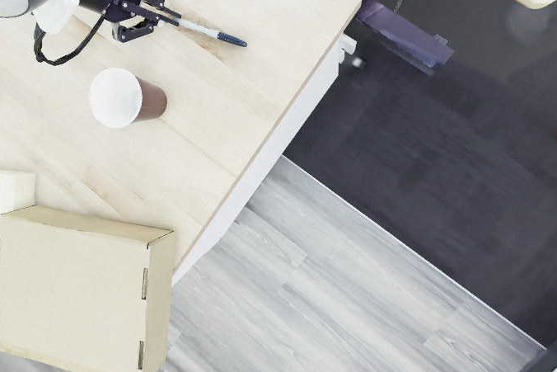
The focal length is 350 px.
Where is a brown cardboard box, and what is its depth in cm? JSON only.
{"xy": [89, 308], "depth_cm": 58.3}
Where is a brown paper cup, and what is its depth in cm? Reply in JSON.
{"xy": [109, 100], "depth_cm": 56.6}
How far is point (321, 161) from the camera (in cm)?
141.8
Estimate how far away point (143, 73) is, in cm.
62.3
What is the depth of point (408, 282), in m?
1.368
